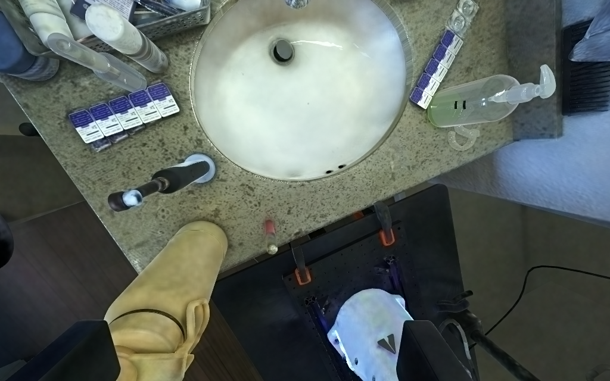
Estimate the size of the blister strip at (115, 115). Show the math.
Actual span ≈ 14.9 cm
Opposite edges: (76, 129), (172, 96)
Span in the image = √((172 − 76)² + (129 − 96)²) = 102 px
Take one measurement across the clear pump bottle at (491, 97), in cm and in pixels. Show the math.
Actual span ≈ 7.1 cm
Opposite edges: (486, 78), (497, 120)
Span in the image = √((497 − 486)² + (120 − 78)²) = 43 px
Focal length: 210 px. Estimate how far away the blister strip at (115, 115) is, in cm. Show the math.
Depth = focal length × actual span / span in the image = 210 × 14.9 / 102 = 30.7 cm
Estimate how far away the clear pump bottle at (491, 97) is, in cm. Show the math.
Depth = focal length × actual span / span in the image = 210 × 7.1 / 43 = 34.7 cm
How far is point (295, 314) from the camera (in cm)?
49.3
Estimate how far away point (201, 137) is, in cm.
36.4
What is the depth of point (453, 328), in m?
0.595
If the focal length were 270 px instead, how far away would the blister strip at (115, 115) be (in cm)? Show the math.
Depth = focal length × actual span / span in the image = 270 × 14.9 / 102 = 39.4 cm
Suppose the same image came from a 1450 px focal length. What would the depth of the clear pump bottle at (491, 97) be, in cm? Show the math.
Depth = focal length × actual span / span in the image = 1450 × 7.1 / 43 = 239.4 cm
